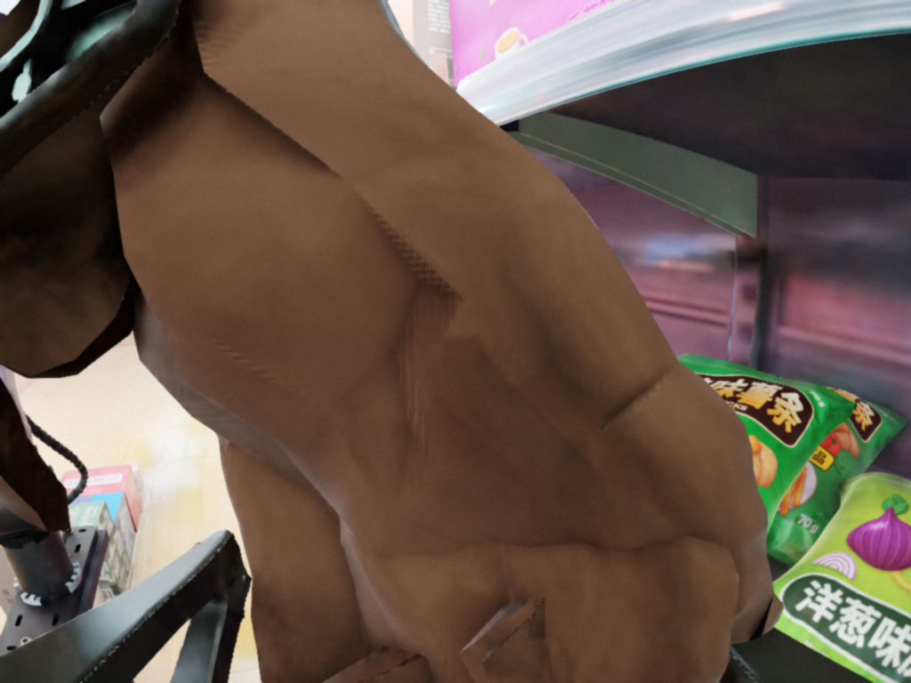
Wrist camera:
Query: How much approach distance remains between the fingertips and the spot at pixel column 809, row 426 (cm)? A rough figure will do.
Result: Looks like 12cm.
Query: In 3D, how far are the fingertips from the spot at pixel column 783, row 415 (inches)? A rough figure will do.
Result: Looks like 10in.
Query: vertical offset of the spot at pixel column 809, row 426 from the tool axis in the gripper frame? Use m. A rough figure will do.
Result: Go 0.06m down.
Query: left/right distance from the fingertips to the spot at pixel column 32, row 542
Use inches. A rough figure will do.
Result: Approximately 13in to the left.
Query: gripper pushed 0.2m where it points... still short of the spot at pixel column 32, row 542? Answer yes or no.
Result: No
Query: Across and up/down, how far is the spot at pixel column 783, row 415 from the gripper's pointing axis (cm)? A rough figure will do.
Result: Go 21cm to the right and 6cm down.
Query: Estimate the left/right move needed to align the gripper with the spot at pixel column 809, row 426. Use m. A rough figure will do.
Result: About 0.23m to the right.
